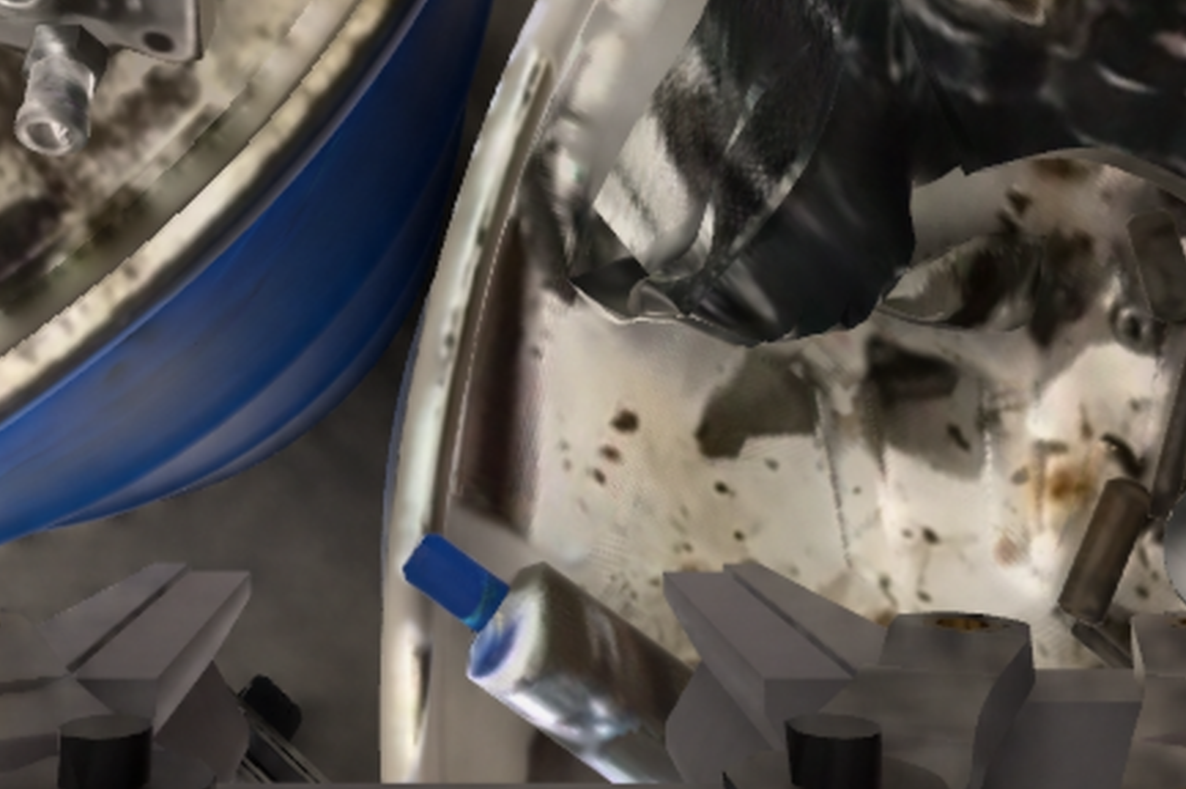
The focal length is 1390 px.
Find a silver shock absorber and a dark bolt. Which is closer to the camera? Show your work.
Silver shock absorber: at (590, 708), depth ~ 23.9 cm
Dark bolt: at (1091, 584), depth ~ 27.1 cm
Comparison: 23.9 < 27.1
Closer to the camera: silver shock absorber
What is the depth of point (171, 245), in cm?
27.0
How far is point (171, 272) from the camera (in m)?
0.270
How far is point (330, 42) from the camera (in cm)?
29.2
